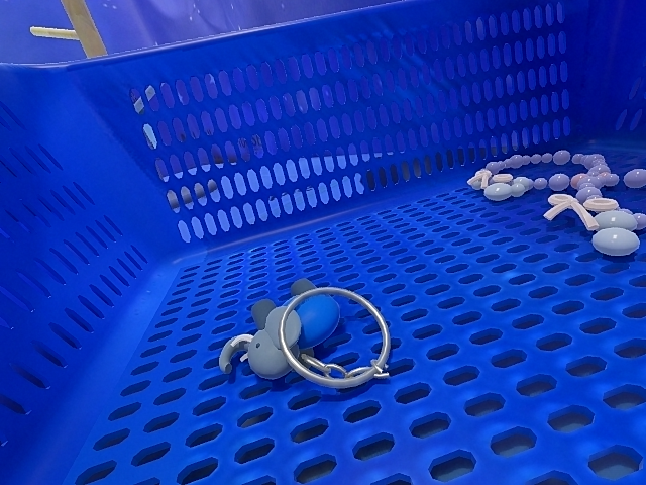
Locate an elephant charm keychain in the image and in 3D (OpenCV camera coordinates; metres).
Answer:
[272,350], at (-0.013, 0.027, 0.072)

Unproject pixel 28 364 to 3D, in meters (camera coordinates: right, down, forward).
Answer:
(-0.077, 0.032, 0.076)

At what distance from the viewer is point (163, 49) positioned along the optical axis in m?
0.14

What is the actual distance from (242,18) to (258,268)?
40.0 cm

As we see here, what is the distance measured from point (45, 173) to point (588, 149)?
28.3 cm

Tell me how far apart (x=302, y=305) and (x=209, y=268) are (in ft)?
0.27

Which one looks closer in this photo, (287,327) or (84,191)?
(287,327)

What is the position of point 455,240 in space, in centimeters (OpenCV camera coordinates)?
(5.4, -0.1, 11.7)

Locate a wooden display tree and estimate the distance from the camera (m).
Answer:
(88, 35), 0.285 m

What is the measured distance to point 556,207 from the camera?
10.6 cm

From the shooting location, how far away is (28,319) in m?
0.08

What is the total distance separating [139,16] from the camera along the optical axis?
541mm

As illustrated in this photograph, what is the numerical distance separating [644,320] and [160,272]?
0.584ft

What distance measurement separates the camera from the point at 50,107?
0.431 feet

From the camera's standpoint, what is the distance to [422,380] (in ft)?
0.22

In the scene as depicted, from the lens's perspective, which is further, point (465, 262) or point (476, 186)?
point (476, 186)

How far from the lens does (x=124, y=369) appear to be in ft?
0.30

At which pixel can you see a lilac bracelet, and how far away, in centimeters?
(612,238), 8.6 centimeters

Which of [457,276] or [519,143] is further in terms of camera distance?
[519,143]

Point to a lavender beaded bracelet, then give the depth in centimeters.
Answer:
(493, 191), 13.8 centimeters

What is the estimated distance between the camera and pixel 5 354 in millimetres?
72
